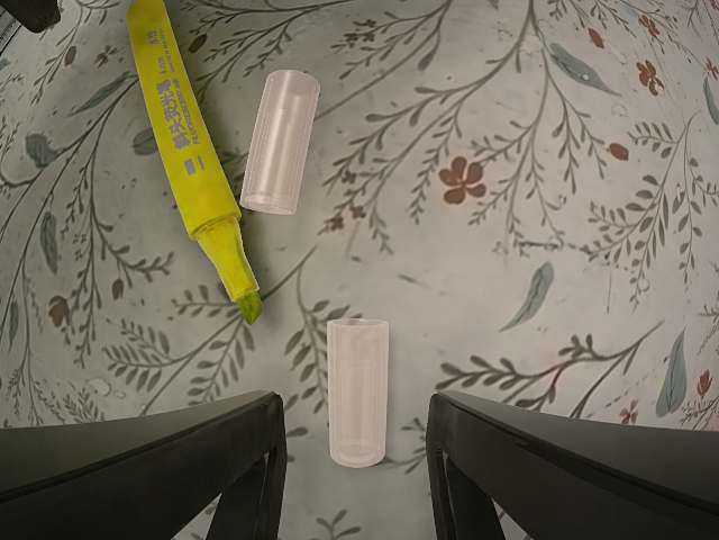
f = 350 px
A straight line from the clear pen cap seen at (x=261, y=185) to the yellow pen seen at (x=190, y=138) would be 2.5 centimetres long.
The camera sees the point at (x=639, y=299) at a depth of 9.5 centimetres.
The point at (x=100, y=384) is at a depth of 9.5 centimetres.
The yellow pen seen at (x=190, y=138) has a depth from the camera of 8.1 centimetres.
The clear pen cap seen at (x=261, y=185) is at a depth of 8.0 centimetres.
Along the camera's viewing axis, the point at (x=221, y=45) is 9.7 centimetres out.
